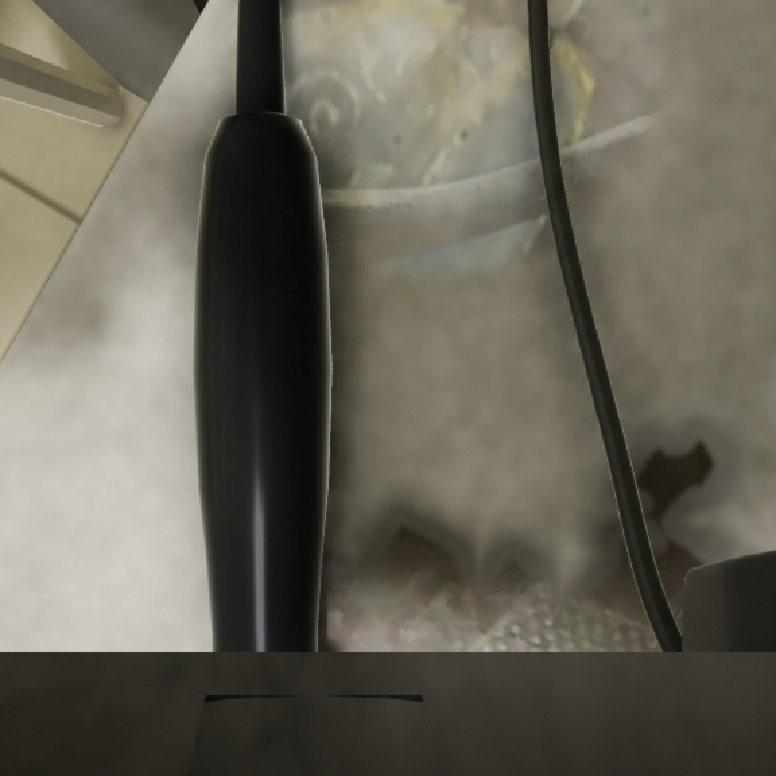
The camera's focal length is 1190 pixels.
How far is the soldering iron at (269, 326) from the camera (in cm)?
20.3
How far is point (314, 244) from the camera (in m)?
0.196
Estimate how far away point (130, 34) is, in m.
0.507
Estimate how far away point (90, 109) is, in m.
0.850
